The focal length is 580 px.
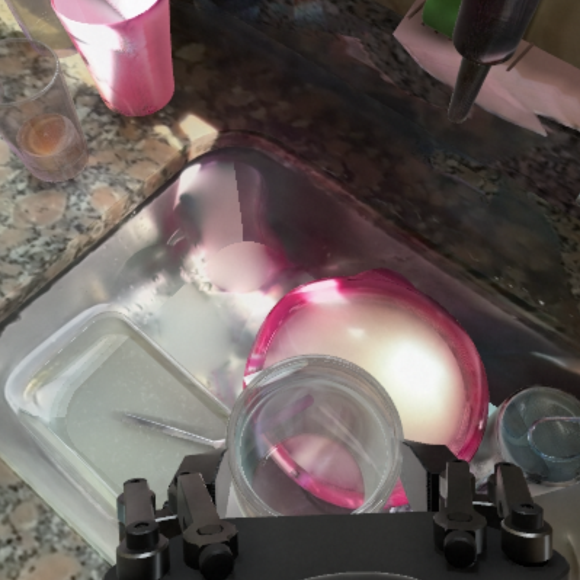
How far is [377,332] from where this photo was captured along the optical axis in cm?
50.4

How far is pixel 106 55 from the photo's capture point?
0.449 meters

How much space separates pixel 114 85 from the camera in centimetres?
48.0

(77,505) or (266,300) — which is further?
(266,300)

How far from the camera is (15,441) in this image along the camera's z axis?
46.8 cm

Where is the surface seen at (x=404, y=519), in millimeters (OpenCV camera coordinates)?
(27, 54, 134)

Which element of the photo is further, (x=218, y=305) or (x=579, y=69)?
(x=218, y=305)

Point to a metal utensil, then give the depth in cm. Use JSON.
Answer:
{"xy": [166, 431], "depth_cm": 51.4}

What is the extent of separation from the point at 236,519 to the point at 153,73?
42.4cm

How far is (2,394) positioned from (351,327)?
0.290 metres

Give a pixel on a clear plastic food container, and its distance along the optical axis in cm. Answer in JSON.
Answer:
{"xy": [102, 383], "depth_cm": 53.9}

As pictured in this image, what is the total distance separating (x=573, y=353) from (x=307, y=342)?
0.701ft

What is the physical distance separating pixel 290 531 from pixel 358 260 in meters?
0.437

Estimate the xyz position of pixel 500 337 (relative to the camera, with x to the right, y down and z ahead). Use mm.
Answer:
(180, 41, 487)

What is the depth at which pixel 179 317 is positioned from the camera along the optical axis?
0.573 m

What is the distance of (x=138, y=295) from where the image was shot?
0.572m

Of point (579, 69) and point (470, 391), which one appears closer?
point (579, 69)

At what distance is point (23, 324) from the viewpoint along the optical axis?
475mm

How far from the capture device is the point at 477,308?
1.581 ft

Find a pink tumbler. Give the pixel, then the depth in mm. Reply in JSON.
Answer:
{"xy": [118, 23], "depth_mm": 422}
